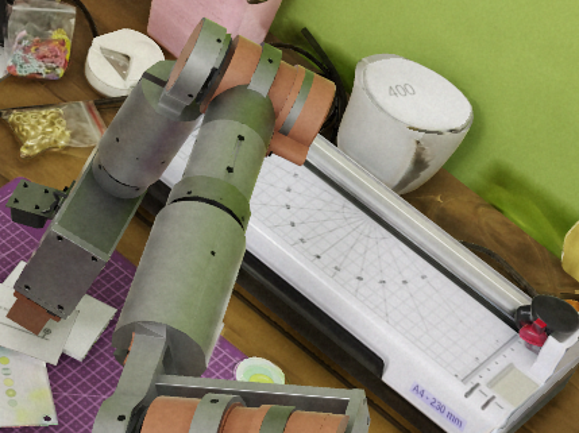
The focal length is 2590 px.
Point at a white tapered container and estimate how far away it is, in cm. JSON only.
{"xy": [396, 146], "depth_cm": 202.4}
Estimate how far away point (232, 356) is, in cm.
191.9
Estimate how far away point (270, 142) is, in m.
1.650
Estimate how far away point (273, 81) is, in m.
1.651
